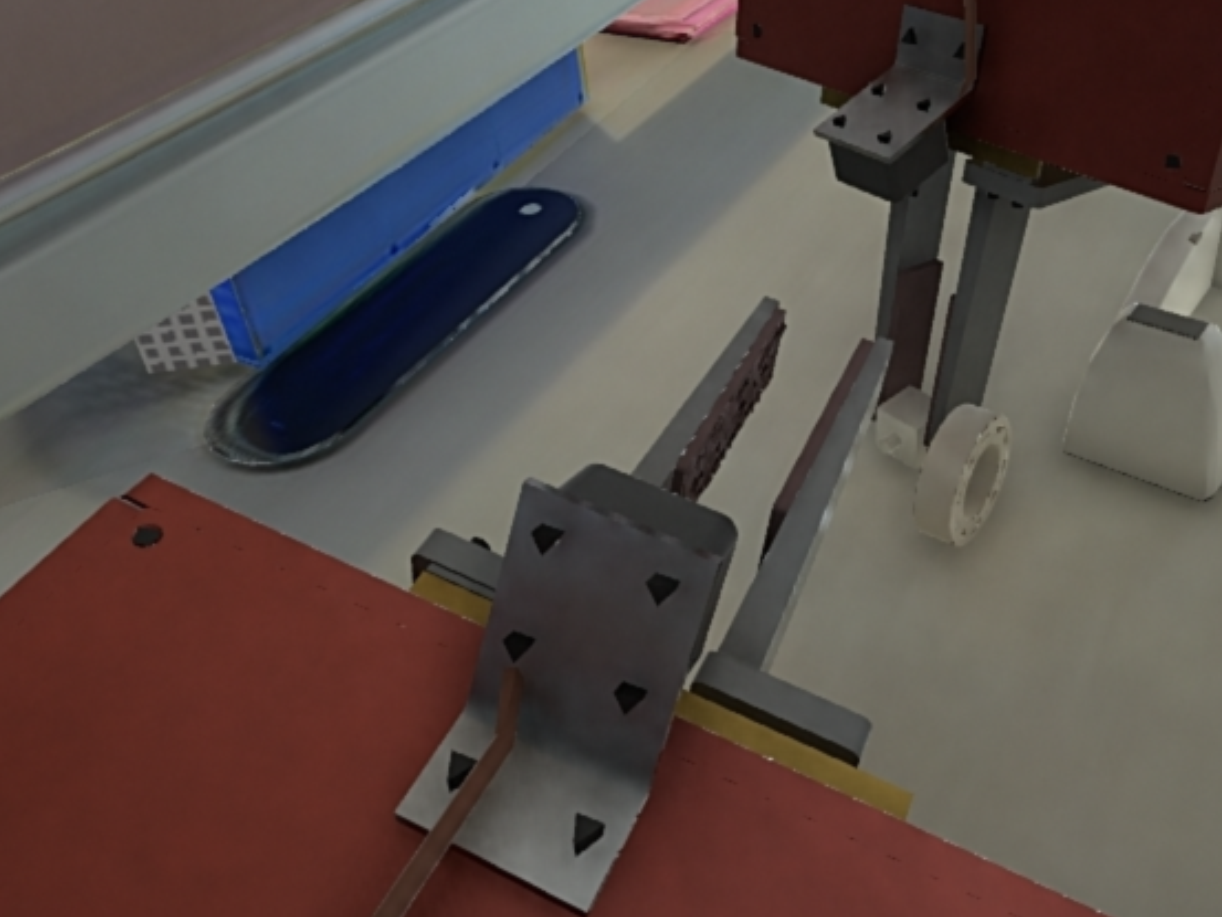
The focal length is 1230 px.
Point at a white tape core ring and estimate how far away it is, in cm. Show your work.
Pixel: (962, 493)
Edge pixels: (938, 538), (986, 409)
Apparent size = √((986 - 938)² + (538 - 409)²) = 138 px
Actual size ≈ 4.1 cm
Depth = focal length · actual size / apparent size = 1230 · 4.1 / 138 = 36.5 cm
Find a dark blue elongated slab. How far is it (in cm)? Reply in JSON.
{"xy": [310, 390], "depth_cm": 47.2}
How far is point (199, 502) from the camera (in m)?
0.191
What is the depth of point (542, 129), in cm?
62.9
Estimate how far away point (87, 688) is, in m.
0.165
